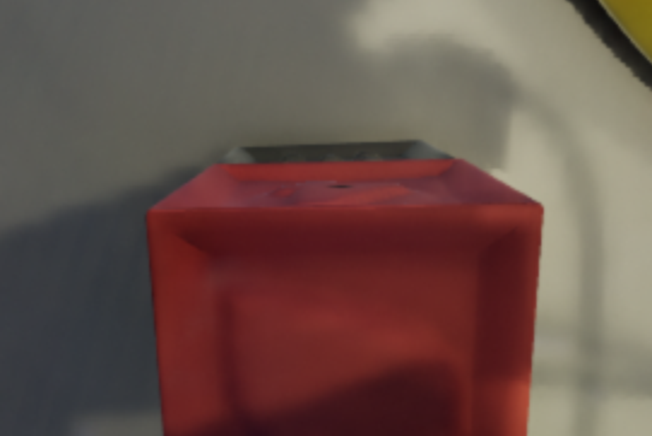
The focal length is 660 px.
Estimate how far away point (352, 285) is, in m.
0.095
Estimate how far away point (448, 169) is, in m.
0.135
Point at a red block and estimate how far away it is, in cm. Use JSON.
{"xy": [362, 345], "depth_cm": 9.4}
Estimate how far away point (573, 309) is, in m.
0.206
